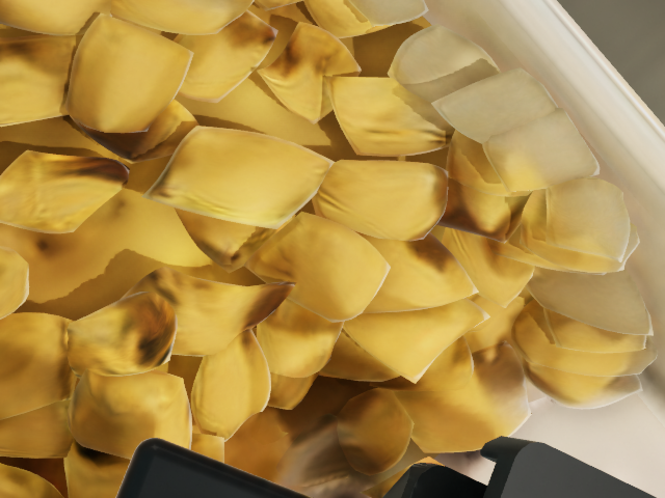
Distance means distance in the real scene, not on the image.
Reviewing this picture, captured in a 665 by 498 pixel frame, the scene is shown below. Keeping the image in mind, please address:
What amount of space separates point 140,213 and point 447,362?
0.286 feet

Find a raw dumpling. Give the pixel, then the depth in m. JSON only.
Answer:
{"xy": [216, 175], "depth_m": 0.514}

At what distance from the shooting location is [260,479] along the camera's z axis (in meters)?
0.416

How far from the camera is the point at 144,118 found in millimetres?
521

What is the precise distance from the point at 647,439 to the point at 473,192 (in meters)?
0.098

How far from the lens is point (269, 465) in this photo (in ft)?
1.845

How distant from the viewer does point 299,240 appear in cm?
52.0

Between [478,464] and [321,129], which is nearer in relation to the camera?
[321,129]

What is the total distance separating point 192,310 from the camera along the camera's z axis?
514mm

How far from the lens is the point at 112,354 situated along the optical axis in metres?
0.503

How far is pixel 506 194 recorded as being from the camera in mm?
526

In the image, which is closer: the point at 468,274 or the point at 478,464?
the point at 468,274

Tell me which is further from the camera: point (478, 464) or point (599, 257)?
point (478, 464)

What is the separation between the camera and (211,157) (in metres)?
0.515

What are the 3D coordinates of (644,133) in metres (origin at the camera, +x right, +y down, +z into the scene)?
(0.068, -0.025, 0.500)

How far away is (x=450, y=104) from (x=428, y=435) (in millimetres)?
99

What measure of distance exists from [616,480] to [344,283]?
84 millimetres

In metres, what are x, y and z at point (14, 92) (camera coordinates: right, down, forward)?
(-0.073, -0.036, 0.524)
